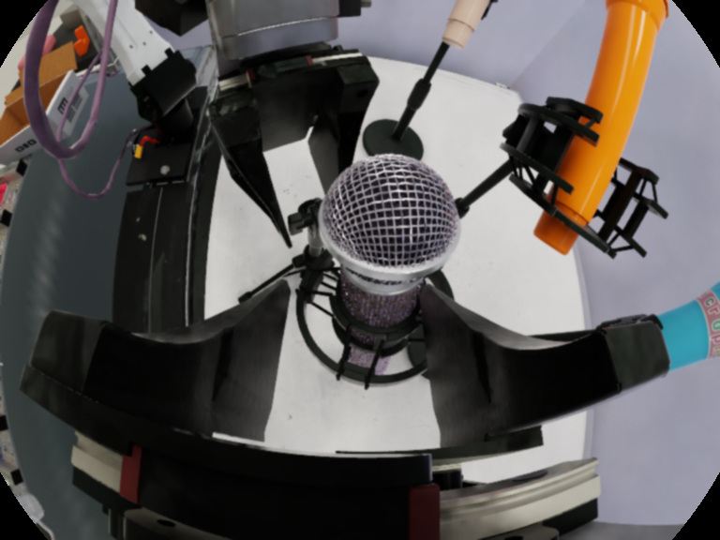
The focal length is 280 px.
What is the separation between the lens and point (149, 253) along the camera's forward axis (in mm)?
336

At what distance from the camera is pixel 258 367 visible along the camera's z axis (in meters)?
0.101

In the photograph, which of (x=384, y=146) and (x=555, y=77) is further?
(x=555, y=77)

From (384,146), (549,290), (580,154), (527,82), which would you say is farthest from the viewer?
(527,82)

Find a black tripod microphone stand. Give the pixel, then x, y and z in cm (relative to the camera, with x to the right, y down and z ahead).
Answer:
[317,265], at (-2.7, -0.3, 17.6)

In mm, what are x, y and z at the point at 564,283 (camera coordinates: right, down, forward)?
(425, 28, 484)

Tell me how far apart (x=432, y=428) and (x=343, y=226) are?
38.6 cm

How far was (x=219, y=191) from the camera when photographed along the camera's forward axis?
0.380 m

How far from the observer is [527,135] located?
118 mm

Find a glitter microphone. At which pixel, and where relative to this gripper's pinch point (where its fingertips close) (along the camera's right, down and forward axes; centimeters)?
(388, 254), offset (1.2, -1.0, -5.0)

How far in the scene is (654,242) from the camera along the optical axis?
0.326m

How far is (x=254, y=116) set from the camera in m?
0.116

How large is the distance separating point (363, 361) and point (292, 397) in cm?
18.8

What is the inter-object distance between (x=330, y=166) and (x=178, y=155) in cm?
32.8

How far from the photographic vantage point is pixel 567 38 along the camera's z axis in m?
0.398

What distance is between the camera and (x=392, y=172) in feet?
0.297

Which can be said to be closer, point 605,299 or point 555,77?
point 605,299

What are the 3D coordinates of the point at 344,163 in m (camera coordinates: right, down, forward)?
(-0.010, -0.070, 0.178)

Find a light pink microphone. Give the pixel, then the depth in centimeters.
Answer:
(462, 28), 18.7 centimeters

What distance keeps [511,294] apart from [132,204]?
64.9 cm
